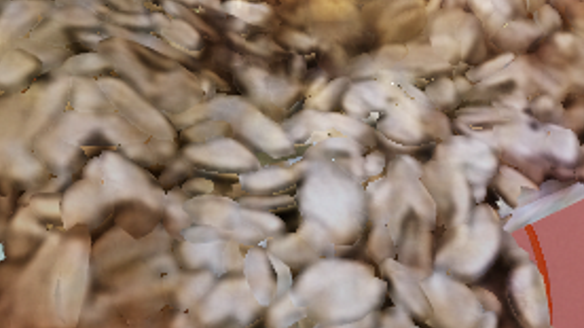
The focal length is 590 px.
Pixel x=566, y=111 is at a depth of 71 millimeters.
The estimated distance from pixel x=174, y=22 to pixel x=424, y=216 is 36 millimeters.
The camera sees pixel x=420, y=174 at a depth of 63 millimeters.
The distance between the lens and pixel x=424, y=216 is 60 millimeters.
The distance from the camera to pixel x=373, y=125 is 69 millimeters.
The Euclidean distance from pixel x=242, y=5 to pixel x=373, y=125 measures 22 millimeters.
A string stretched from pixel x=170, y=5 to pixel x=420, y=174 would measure 35 millimeters.
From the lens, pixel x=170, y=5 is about 71 millimeters away.
